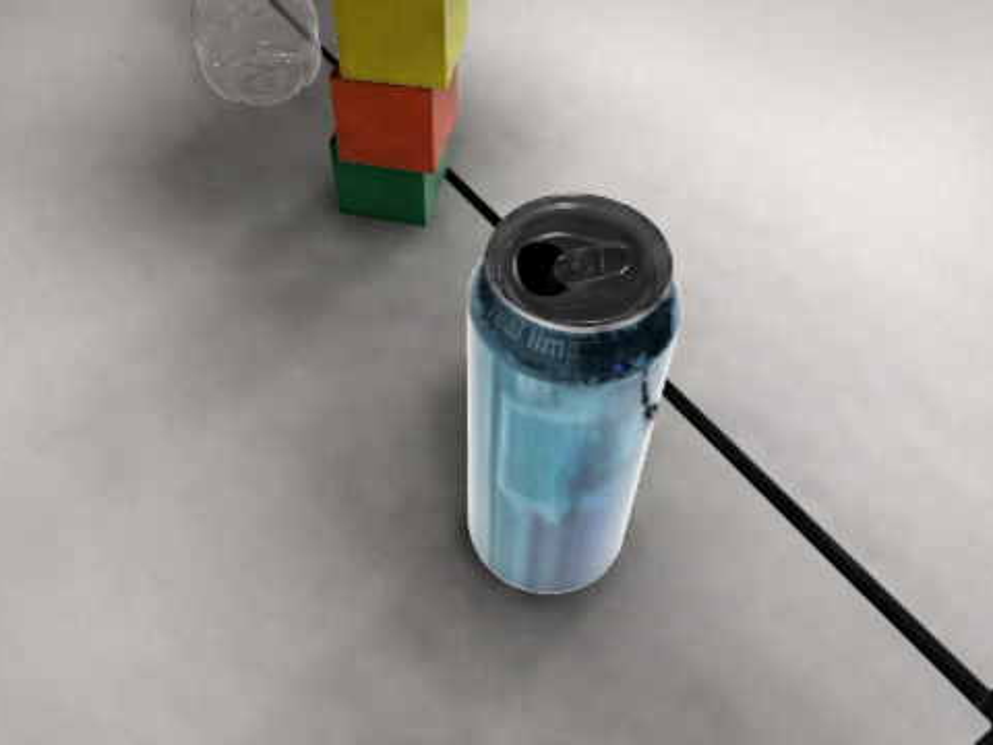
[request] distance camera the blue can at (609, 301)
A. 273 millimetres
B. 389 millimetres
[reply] A
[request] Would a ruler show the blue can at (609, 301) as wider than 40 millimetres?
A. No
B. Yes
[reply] B
